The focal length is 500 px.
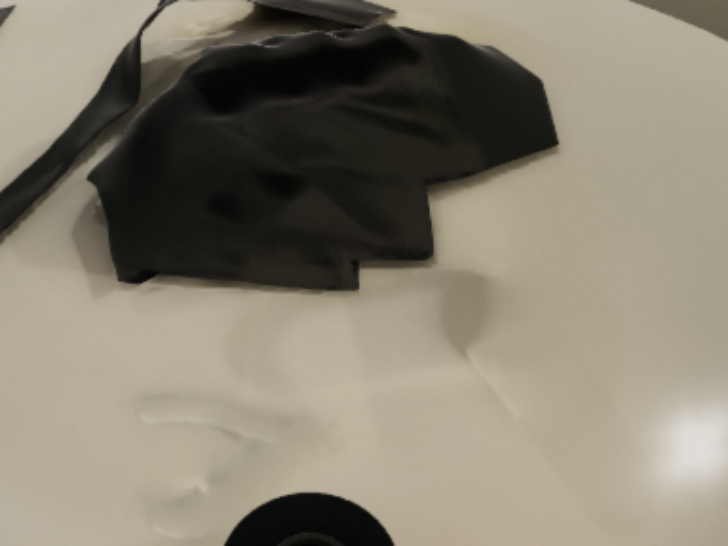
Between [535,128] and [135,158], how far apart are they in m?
0.33

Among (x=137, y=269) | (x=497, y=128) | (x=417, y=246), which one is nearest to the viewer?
(x=137, y=269)

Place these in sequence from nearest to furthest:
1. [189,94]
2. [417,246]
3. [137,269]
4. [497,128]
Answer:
1. [137,269]
2. [417,246]
3. [189,94]
4. [497,128]

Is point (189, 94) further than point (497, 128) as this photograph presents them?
No

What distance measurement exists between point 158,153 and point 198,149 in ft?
0.10

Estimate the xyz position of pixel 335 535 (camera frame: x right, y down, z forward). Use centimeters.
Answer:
(-0.6, 7.2, 12.5)

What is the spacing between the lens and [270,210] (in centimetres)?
31.7

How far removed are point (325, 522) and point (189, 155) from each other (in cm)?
27.1

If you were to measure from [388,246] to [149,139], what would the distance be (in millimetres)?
184

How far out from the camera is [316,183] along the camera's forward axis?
0.33 metres

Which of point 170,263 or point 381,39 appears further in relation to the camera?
point 381,39

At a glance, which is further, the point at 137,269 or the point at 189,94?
the point at 189,94

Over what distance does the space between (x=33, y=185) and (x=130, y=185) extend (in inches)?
4.00

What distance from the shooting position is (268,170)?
32.8 centimetres

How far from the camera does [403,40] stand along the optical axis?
1.367 ft

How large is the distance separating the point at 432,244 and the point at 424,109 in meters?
0.12

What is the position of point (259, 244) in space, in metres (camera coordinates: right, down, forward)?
(-0.065, -0.017, 0.306)

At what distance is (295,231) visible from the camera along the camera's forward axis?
12.30 inches

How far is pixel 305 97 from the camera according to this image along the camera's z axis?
375mm

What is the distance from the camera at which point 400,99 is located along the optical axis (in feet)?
1.25

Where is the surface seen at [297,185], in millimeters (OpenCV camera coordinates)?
(-44, -57, 324)

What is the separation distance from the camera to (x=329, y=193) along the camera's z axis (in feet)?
1.06

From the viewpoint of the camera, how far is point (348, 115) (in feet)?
1.19
